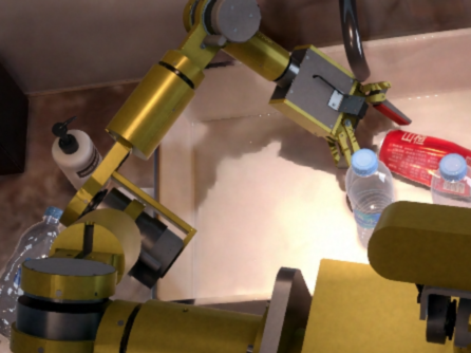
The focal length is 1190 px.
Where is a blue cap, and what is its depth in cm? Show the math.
Location: (458, 170)
Endpoints: (453, 153), (453, 181)
Apparent size = 181 - 153 = 28 px
Physical size ≈ 3.5 cm
Distance from the camera = focal length · physical size / apparent size = 1190 · 3.5 / 28 = 148.8 cm
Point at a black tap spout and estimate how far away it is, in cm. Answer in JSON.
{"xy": [353, 32], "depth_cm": 156.0}
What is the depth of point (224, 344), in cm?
105.8
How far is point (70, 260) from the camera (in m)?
1.182
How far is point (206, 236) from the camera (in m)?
1.759
